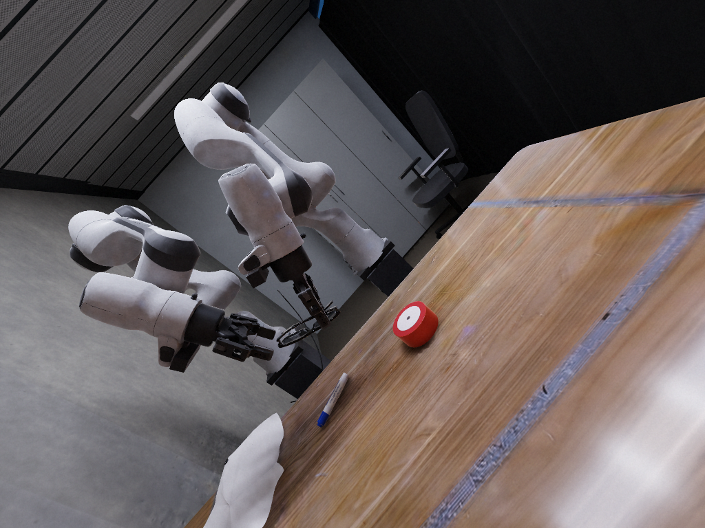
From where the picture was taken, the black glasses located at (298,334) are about 59.8 cm away.
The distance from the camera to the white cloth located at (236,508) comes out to 55.6 cm.
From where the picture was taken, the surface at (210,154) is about 63.4 cm away.
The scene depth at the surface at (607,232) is 39.5 cm.
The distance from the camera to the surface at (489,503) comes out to 28.8 cm.
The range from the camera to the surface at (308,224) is 95.1 cm.
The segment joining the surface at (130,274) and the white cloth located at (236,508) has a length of 165.5 cm.
